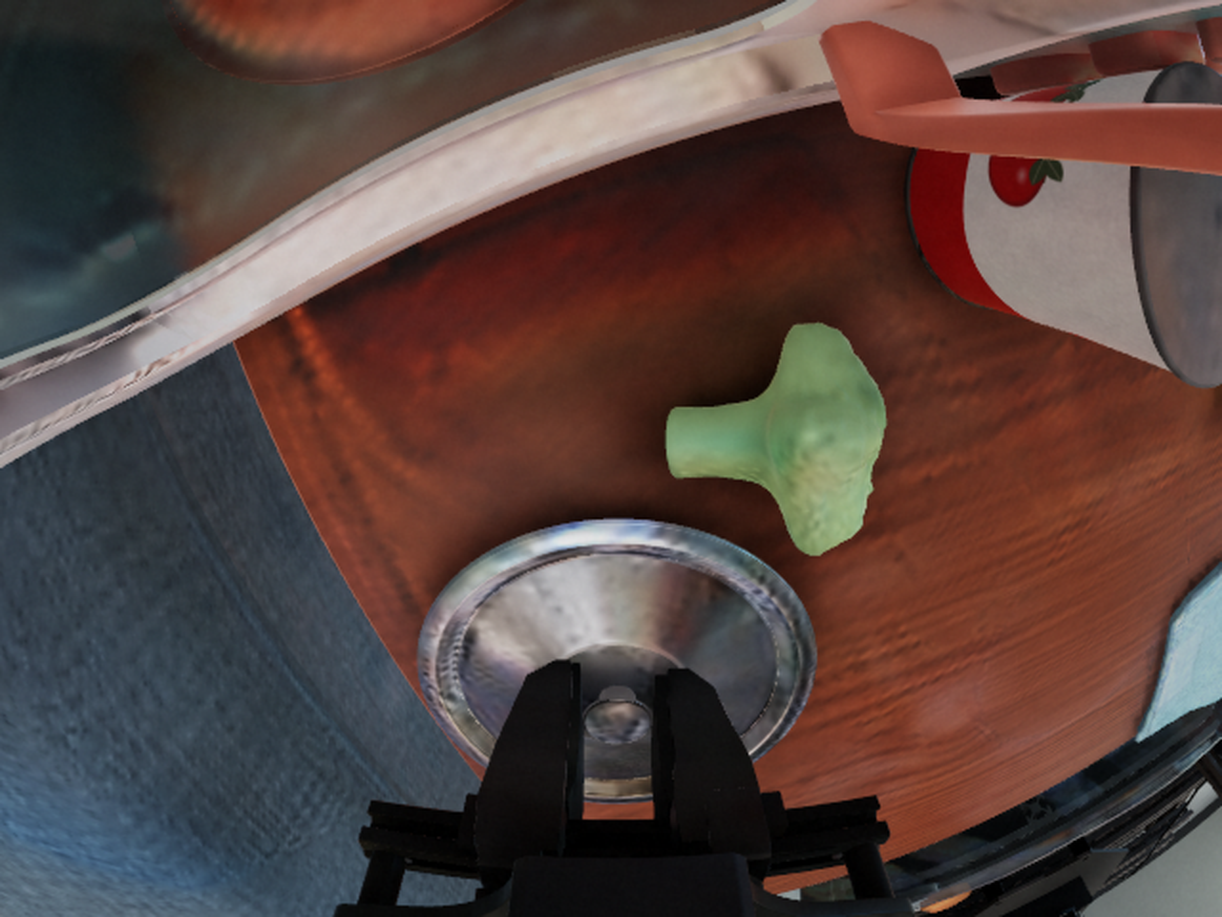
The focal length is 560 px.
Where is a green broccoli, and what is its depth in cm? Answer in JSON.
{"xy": [816, 432], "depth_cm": 8.2}
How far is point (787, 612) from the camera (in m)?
0.118
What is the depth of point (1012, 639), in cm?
14.1
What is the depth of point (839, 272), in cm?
10.1
